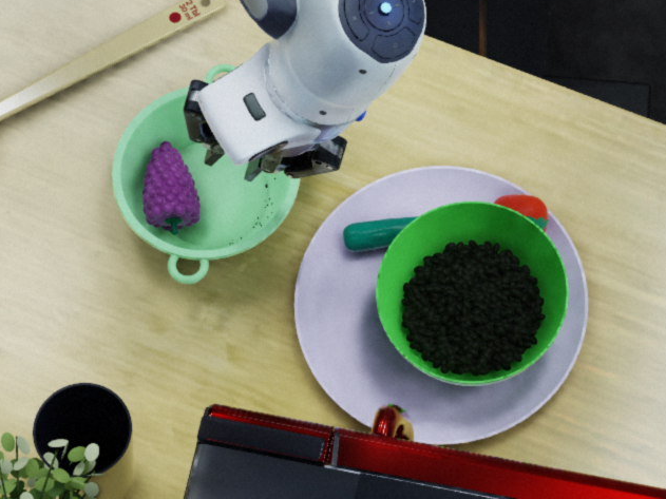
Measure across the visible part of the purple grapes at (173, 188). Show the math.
Actual size ~ 4.4 cm
Edges: (143, 188), (196, 188)
Apparent size = 196 - 143 = 53 px
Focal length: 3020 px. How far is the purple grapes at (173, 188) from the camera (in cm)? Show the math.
Depth = focal length * actual size / apparent size = 3020 * 4.4 / 53 = 250.7 cm
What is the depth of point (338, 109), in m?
2.252
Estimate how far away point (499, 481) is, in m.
2.191
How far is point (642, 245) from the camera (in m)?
2.577
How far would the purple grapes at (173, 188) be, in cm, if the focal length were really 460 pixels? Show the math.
Depth = focal length * actual size / apparent size = 460 * 4.4 / 53 = 38.2 cm
